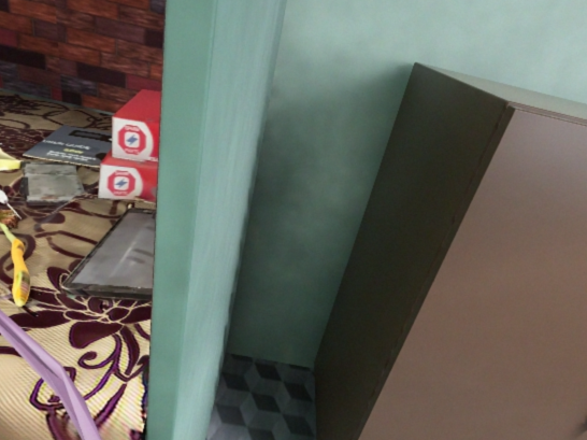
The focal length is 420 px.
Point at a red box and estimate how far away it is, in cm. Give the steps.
Position in the image: (128, 175)
Endpoints: (126, 198), (129, 159)
Apparent size = √((129 - 126)² + (198 - 159)²) = 39 px
Physical size ≈ 5.5 cm
Distance = focal length × physical size / apparent size = 420 × 5.5 / 39 = 59.2 cm
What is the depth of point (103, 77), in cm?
91.0
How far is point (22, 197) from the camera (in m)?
0.554
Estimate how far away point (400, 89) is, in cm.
90.7
